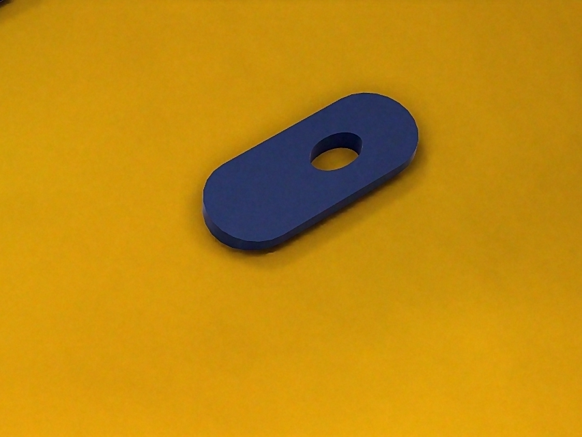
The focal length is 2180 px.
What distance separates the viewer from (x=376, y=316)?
1.611 feet

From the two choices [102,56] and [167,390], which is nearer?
[167,390]

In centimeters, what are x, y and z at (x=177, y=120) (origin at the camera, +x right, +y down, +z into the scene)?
(-2.7, -2.3, 51.8)

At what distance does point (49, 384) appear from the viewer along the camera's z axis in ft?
1.560

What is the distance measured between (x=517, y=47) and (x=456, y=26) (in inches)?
0.62

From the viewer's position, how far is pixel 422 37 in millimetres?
537

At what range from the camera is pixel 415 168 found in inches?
20.26

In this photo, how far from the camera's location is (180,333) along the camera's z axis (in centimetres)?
48.5

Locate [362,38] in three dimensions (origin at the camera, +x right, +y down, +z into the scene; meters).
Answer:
(0.018, -0.044, 0.536)

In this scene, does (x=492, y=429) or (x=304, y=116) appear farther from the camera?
(x=304, y=116)

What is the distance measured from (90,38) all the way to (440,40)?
8.6cm

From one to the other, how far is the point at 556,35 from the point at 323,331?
0.106m

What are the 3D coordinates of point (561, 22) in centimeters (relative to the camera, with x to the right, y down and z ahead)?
(6.7, -4.9, 54.3)

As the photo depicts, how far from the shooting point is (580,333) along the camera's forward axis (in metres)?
0.492

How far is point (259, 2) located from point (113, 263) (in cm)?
8.5

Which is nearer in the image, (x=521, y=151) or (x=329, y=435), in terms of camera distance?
(x=329, y=435)

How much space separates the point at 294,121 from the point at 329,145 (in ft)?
0.040

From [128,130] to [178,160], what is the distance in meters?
0.015

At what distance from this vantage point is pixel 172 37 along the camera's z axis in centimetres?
53.2

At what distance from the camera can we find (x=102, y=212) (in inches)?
19.75

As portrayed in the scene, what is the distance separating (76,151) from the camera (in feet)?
1.676
